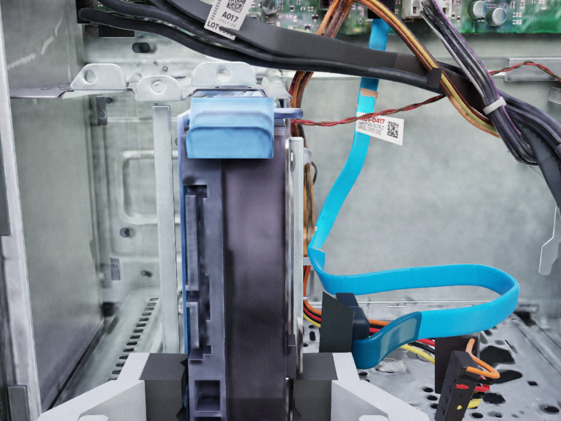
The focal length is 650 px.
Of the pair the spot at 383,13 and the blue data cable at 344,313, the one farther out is the spot at 383,13.
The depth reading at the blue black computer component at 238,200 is 13 cm.
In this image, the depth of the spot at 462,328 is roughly 17 cm.
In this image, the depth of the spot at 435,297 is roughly 36 cm.
